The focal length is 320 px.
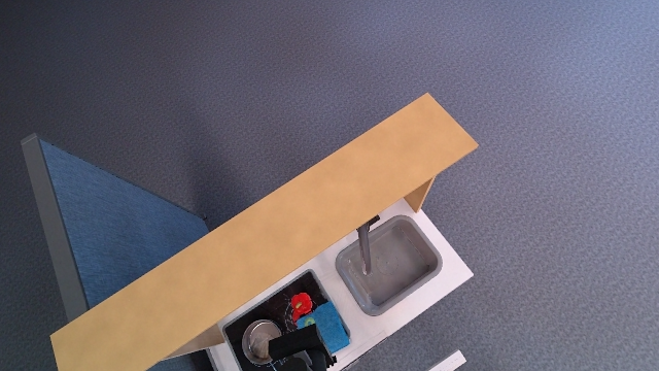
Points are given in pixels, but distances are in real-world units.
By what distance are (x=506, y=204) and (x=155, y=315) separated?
1473 millimetres

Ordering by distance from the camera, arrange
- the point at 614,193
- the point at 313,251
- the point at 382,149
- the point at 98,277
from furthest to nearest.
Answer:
the point at 614,193, the point at 98,277, the point at 382,149, the point at 313,251

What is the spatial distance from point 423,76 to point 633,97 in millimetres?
1000

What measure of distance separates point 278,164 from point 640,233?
64.99 inches

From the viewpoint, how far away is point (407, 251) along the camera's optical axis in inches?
35.27

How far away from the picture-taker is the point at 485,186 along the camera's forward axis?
1.51 metres

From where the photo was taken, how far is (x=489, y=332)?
130.3 cm

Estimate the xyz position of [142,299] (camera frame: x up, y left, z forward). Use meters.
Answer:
(-0.156, 0.257, 0.440)

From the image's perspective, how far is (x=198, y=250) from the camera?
0.45 m

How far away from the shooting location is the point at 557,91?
162.8 centimetres

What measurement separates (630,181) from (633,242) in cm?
27.8

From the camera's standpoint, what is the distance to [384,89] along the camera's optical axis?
1767 millimetres

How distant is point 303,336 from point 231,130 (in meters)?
1.47

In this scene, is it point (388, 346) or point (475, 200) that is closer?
point (388, 346)

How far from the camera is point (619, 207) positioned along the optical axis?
4.596 ft

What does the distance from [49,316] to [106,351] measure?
162.8 centimetres

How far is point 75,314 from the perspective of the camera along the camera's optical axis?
649 mm

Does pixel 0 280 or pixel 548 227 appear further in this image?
pixel 0 280

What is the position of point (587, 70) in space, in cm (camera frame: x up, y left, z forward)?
(58.9, -132.3, 164.6)

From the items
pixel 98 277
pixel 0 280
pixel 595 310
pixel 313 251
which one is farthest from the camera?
pixel 0 280

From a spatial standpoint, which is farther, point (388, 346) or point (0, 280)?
point (0, 280)

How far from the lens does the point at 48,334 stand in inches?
60.64

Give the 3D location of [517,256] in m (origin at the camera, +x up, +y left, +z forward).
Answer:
(-0.305, -0.813, 1.388)
